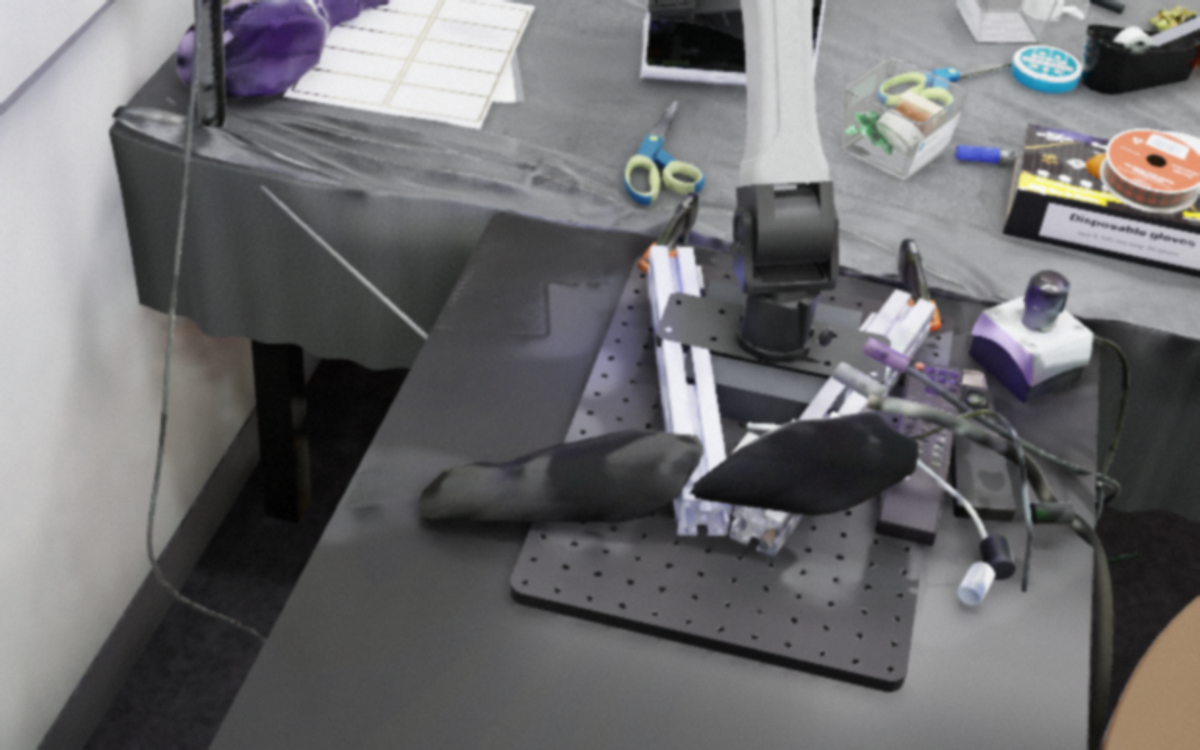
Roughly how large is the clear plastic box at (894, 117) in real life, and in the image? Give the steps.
Actual size ~ 12.1 cm
Edges: (873, 166), (917, 67)
Apparent size = sqrt((917 - 873)**2 + (166 - 67)**2) = 108 px
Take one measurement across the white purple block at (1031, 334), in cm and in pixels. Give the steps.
Actual size ~ 9.3 cm
Edges: (1007, 303), (1071, 384)
Apparent size = sqrt((1071 - 1007)**2 + (384 - 303)**2) = 103 px
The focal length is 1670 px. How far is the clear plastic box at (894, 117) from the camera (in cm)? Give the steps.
Depth = focal length * actual size / apparent size = 1670 * 12.1 / 108 = 187.1 cm
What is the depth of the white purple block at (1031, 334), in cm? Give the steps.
Depth = focal length * actual size / apparent size = 1670 * 9.3 / 103 = 150.8 cm
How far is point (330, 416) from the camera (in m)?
2.47
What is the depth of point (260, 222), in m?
1.74
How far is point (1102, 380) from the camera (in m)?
1.65
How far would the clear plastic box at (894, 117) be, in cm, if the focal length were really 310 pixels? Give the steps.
Depth = focal length * actual size / apparent size = 310 * 12.1 / 108 = 34.7 cm
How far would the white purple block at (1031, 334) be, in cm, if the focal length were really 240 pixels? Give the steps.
Depth = focal length * actual size / apparent size = 240 * 9.3 / 103 = 21.7 cm
